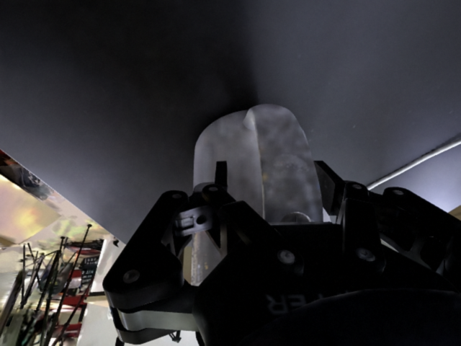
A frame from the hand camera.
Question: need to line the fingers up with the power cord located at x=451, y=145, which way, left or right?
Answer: Right.

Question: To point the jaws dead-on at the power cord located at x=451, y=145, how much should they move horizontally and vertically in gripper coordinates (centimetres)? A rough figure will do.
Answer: 25 cm to the right, then 2 cm down.

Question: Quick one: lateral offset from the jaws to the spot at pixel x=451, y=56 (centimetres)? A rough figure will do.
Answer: 16 cm to the right.

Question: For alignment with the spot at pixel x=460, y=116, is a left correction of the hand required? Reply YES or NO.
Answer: NO.

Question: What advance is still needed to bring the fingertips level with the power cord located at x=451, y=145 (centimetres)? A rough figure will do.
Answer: ~11 cm.

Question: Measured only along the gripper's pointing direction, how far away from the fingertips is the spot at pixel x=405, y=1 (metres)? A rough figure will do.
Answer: ~0.04 m.

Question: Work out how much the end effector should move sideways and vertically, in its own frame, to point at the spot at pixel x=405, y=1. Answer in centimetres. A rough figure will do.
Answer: 10 cm to the right, then 11 cm up.

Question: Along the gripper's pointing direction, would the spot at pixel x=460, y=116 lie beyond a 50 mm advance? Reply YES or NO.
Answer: YES.

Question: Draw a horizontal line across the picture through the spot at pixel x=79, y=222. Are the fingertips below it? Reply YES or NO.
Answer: NO.

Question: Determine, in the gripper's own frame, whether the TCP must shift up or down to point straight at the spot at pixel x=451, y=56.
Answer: Up.

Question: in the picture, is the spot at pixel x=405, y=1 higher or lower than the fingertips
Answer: Higher.

